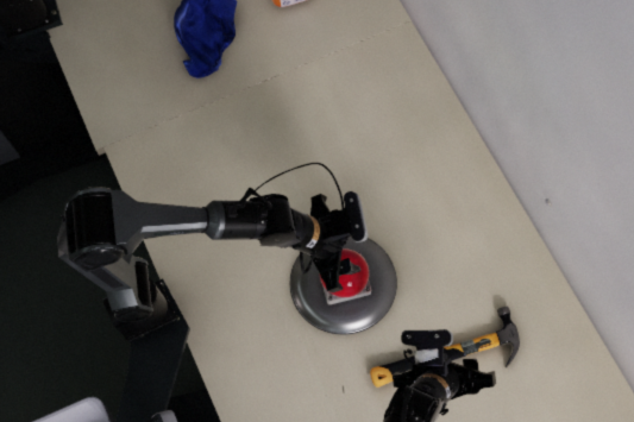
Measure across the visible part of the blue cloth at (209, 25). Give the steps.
Actual span ≈ 12.8 cm
Endpoints: (176, 10), (234, 37)
Span in pixels = √((234 − 176)² + (37 − 10)²) = 64 px
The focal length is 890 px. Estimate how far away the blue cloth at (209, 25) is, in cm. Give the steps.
Depth = focal length × actual span / span in pixels = 890 × 12.8 / 64 = 178.0 cm
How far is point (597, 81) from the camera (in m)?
1.263
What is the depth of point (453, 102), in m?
1.823
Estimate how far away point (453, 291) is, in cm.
167.2
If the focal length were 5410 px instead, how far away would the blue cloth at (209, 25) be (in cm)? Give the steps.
Depth = focal length × actual span / span in pixels = 5410 × 12.8 / 64 = 1082.0 cm
